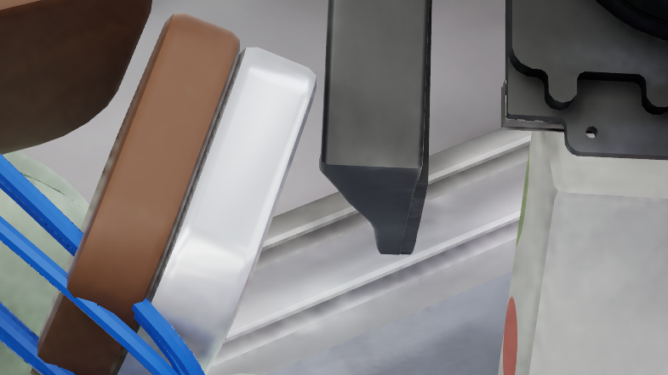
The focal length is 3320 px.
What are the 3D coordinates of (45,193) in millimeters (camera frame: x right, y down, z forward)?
(-63, 1, 721)

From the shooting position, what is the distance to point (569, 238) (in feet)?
2.425

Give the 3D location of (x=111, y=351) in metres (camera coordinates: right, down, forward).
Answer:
(-0.043, 0.032, 0.648)

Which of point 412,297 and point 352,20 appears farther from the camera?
point 412,297

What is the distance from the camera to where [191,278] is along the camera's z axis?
0.632 metres

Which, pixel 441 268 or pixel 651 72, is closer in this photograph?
pixel 651 72

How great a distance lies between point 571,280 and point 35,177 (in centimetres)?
12.2

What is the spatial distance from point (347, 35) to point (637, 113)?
0.063 meters

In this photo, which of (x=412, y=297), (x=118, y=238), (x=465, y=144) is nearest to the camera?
(x=118, y=238)

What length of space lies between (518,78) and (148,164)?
8.0 cm

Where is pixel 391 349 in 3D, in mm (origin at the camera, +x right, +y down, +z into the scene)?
(16, 43, 889)

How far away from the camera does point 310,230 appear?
95.9 centimetres

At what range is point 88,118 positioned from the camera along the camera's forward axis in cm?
70.4

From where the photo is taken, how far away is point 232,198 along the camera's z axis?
640mm

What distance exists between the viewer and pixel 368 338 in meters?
0.892

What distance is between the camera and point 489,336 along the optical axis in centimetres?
89.9

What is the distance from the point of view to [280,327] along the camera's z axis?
0.922 metres

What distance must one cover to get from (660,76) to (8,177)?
131 mm

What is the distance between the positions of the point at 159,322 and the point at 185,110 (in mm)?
43

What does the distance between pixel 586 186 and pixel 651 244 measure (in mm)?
20

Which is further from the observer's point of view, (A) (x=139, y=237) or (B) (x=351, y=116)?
(B) (x=351, y=116)

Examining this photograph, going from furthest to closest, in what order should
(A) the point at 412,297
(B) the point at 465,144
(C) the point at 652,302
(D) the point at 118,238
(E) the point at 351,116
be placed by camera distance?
(B) the point at 465,144 → (A) the point at 412,297 → (C) the point at 652,302 → (E) the point at 351,116 → (D) the point at 118,238

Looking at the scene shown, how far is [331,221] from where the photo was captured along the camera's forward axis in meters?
0.964
